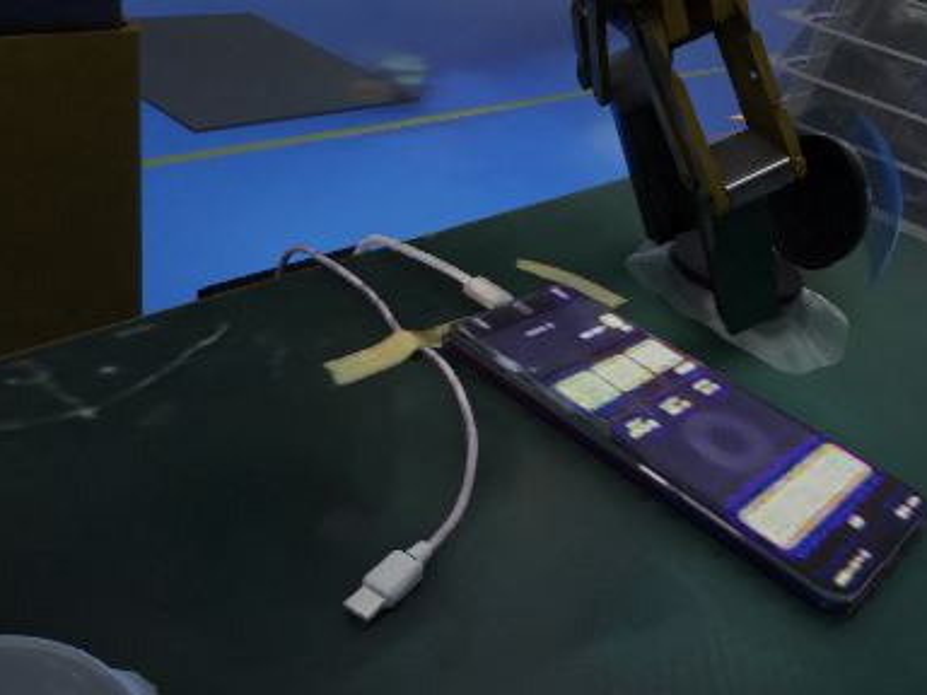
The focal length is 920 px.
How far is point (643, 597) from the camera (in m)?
0.241
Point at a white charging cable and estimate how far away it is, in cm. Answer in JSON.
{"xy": [469, 421], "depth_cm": 28.5}
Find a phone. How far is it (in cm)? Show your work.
Position in the image: (592, 387)
Edge pixels: (469, 316), (889, 564)
Size in pixels = √((889 − 469)² + (564 − 316)²) = 488 px
True size ≈ 15.5 cm
Depth = focal length × true size ÷ size in pixels = 920 × 15.5 ÷ 488 = 29.2 cm
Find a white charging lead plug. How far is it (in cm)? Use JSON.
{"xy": [365, 606], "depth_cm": 21.5}
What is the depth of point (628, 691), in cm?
21.5
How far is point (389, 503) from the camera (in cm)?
25.3
